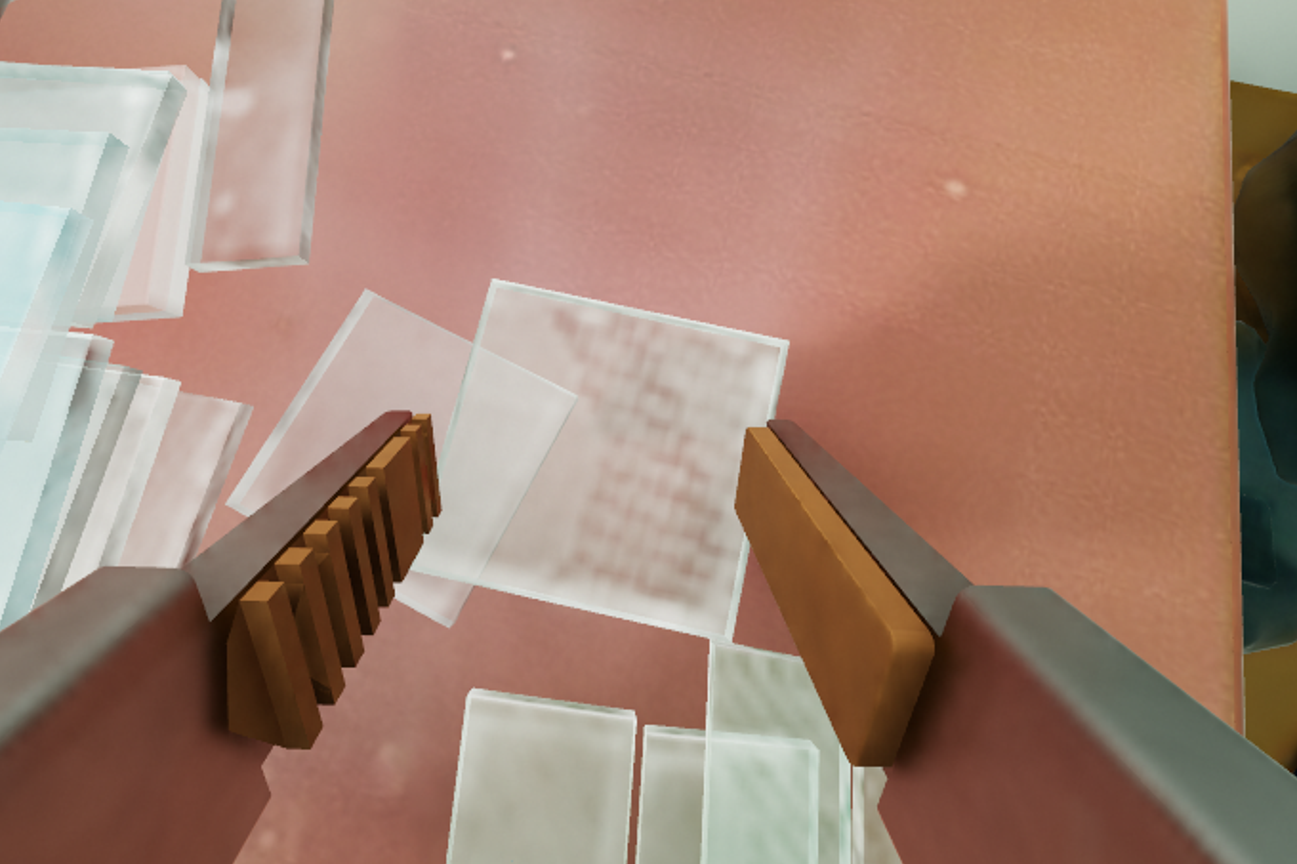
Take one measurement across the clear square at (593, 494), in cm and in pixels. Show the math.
Real size ≈ 4.7 cm
Edge pixels: (570, 606), (633, 309)
Size in the image = sqrt((633 - 570)^2 + (606 - 309)^2) = 304 px
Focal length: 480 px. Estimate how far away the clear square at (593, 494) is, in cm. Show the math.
Depth = focal length * real size / size in the image = 480 * 4.7 / 304 = 7.4 cm
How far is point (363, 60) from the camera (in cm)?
11.3
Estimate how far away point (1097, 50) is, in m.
0.12
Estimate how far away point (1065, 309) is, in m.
0.10
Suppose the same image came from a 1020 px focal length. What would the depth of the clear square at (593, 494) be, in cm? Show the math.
Depth = focal length * real size / size in the image = 1020 * 4.7 / 304 = 15.8 cm
